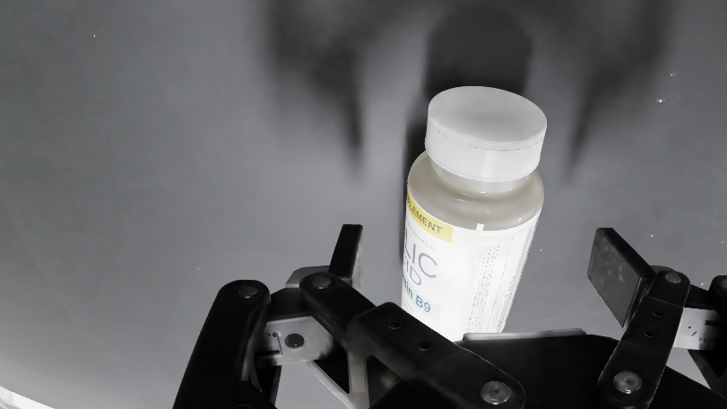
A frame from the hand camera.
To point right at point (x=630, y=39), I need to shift 6 centimeters right and 8 centimeters up.
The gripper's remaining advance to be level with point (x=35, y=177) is 2 centimeters.
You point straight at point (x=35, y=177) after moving 22 centimeters left and 2 centimeters up.
